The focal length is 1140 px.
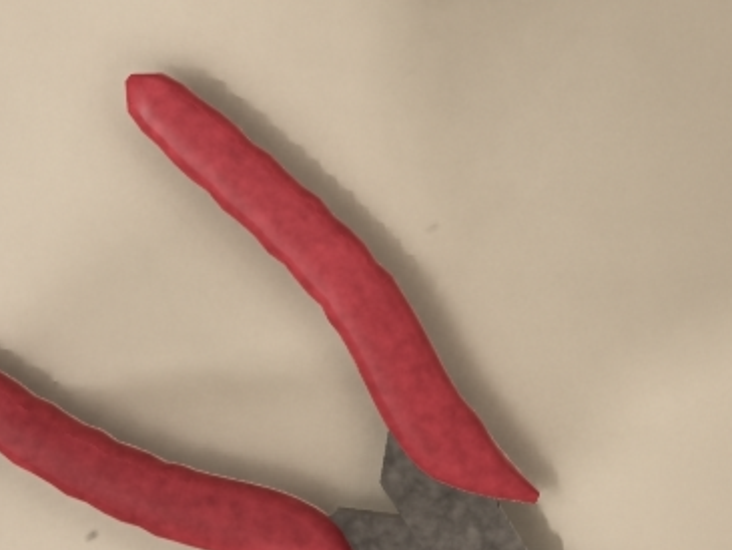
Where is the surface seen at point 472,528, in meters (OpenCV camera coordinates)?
(0.018, 0.043, 0.195)

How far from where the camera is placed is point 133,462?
0.198 m

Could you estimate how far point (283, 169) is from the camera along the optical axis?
7.45 inches

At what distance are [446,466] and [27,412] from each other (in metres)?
0.073

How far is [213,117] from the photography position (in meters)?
0.187

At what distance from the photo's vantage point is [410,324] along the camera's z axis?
189mm

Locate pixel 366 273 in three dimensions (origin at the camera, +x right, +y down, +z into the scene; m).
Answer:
(0.000, 0.000, 0.188)

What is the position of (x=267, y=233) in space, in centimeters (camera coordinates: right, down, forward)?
(-1.6, -0.7, 18.8)

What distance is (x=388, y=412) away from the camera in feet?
0.630

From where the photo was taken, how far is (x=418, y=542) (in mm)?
199

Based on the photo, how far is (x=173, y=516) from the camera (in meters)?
0.198

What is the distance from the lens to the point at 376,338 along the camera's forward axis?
18.9 centimetres

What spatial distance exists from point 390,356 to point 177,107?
5.4 centimetres

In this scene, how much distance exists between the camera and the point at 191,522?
0.648ft
